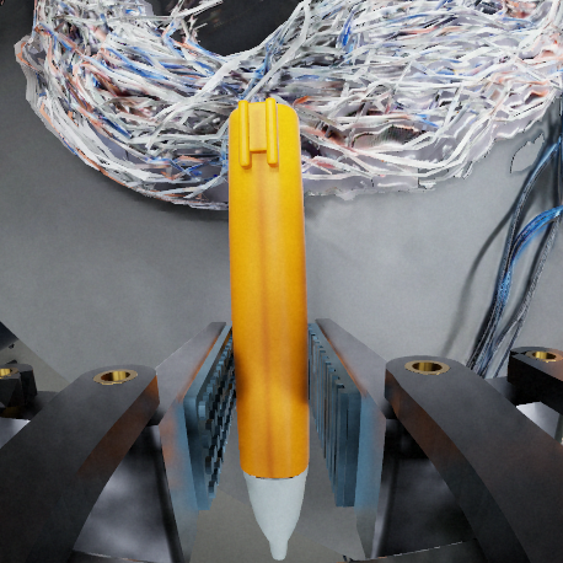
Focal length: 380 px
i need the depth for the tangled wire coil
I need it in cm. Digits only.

12.1

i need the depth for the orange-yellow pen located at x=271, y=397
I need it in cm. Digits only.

10.0

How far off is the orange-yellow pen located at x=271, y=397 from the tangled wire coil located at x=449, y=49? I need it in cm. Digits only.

15.5

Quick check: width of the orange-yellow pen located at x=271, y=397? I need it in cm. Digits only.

2.0

